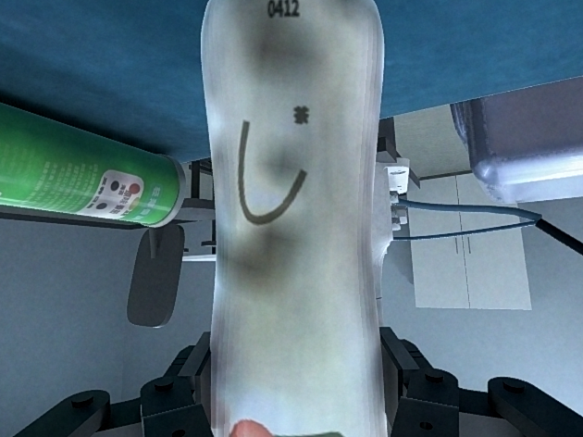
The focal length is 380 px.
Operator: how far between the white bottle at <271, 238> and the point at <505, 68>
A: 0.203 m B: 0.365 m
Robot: A: 0.203 m
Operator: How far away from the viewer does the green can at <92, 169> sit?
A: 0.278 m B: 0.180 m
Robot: A: 0.278 m
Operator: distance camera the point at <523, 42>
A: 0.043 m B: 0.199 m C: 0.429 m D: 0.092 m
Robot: B: 0.199 m
